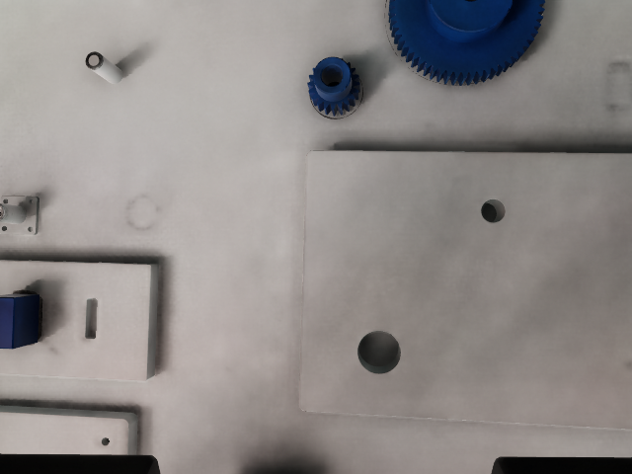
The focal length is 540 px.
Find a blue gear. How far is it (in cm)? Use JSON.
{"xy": [338, 99], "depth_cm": 22.1}
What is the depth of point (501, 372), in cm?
21.1
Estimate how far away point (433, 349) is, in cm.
21.3
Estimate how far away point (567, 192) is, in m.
0.211
